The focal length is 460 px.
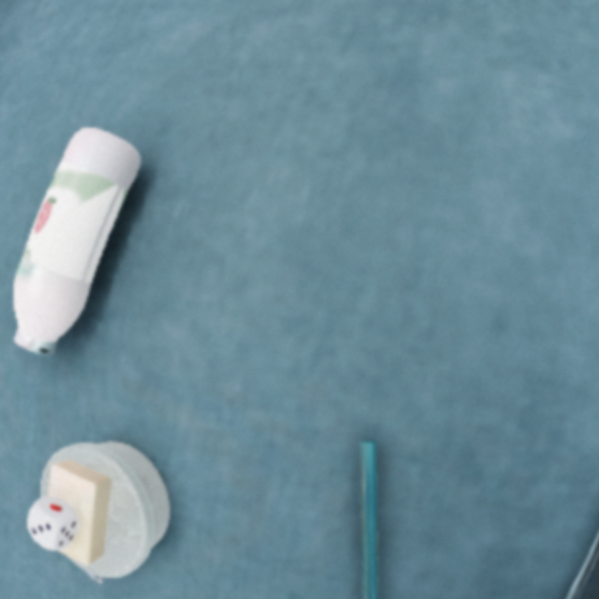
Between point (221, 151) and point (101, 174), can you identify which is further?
point (221, 151)

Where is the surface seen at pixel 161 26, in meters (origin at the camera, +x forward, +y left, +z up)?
(0.246, 0.093, 0.168)

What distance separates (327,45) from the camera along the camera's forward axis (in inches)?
8.70

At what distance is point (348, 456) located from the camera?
193mm

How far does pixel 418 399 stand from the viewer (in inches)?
7.50

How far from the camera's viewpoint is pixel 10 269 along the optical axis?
0.804ft

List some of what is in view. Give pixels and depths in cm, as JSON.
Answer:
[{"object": "pencil", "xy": [368, 513], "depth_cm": 18.2}, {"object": "cream block", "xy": [95, 516], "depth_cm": 17.1}]

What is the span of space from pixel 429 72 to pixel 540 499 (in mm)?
215

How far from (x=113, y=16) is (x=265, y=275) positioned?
21.9cm

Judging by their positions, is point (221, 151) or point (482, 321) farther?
point (221, 151)

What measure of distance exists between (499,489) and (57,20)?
16.16 inches

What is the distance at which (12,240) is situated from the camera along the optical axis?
24.7cm

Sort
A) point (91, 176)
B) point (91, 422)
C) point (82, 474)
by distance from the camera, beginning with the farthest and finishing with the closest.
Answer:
point (91, 422) → point (91, 176) → point (82, 474)

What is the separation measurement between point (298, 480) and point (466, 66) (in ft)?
0.717

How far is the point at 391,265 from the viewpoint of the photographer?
0.655ft

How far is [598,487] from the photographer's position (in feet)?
0.550

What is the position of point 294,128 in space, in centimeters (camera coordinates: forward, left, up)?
(21.8, 0.5, 8.4)

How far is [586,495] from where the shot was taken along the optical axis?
6.63 inches
